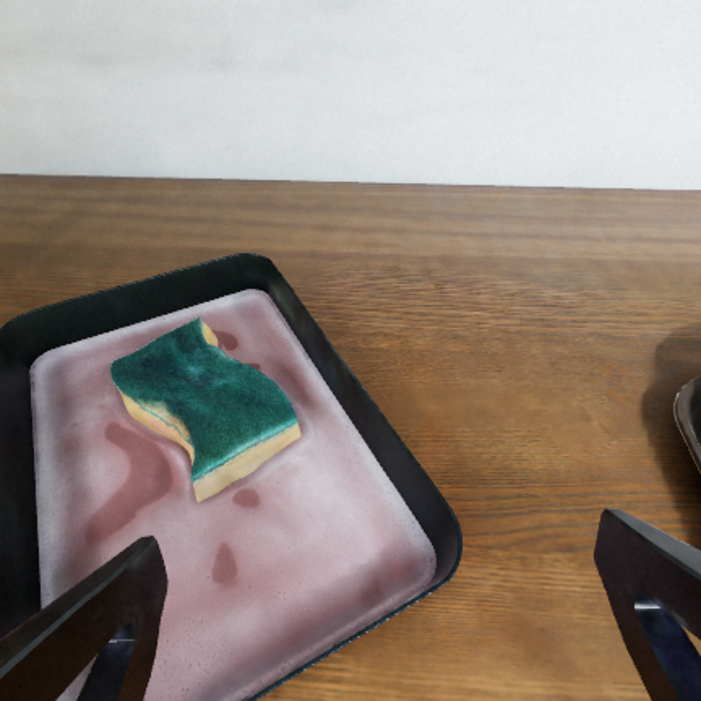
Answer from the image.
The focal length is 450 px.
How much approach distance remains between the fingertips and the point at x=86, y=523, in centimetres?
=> 11.0
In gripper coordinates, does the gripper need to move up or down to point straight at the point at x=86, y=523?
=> down
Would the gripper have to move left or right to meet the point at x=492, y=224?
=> right
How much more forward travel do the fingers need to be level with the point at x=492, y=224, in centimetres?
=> 40.0
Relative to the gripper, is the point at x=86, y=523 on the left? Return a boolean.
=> true
